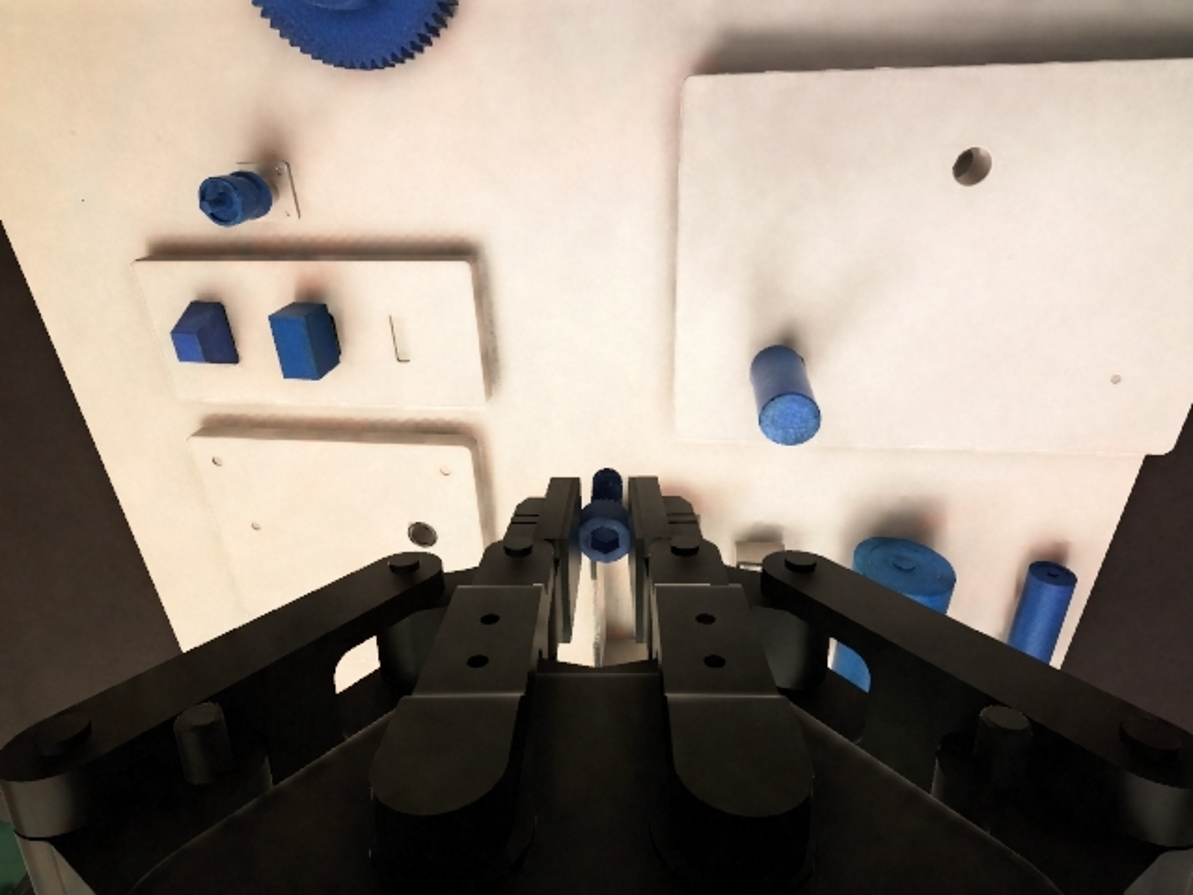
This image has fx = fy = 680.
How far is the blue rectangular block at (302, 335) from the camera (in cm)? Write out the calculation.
True size ~ 2.7 cm
Edge pixels: (295, 302), (313, 380)
Apparent size = sqrt((313 - 295)**2 + (380 - 302)**2) = 80 px
Distance from the camera = focal length * true size / apparent size = 680 * 2.7 / 80 = 23.0 cm
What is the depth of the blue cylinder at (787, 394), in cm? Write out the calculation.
True size ~ 1.5 cm
Edge pixels: (755, 405), (810, 387)
Apparent size = sqrt((810 - 755)**2 + (405 - 387)**2) = 58 px
Distance from the camera = focal length * true size / apparent size = 680 * 1.5 / 58 = 17.6 cm
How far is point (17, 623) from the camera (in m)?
0.341
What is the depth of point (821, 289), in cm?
19.6
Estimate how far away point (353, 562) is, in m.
0.275
